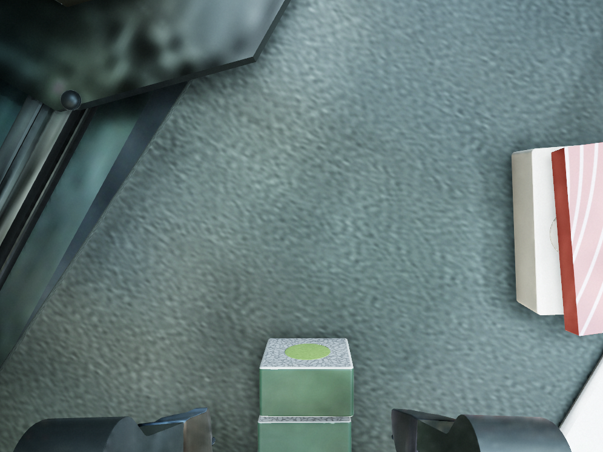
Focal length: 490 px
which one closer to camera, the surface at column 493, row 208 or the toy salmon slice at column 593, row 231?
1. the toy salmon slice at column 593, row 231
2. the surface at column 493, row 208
1. the toy salmon slice at column 593, row 231
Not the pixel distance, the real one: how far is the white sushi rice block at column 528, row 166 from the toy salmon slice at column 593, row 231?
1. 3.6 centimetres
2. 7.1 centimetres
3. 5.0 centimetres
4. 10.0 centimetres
1. 3.6 centimetres
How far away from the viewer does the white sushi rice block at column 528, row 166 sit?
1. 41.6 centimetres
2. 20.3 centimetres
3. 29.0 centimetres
2. 20.3 centimetres
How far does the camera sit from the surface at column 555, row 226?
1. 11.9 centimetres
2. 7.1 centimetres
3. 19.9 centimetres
3. 19.9 centimetres
